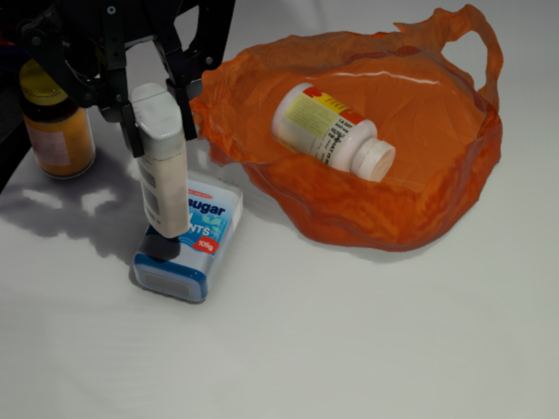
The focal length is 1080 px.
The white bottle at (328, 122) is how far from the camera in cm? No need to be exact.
87 cm
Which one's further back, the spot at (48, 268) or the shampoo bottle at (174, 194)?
The spot at (48, 268)
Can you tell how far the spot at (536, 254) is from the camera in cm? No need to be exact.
87 cm
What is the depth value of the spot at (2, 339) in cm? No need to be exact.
82 cm
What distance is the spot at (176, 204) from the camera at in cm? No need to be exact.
73 cm
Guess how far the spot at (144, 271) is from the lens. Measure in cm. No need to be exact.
82 cm
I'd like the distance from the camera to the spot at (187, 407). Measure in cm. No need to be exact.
79 cm
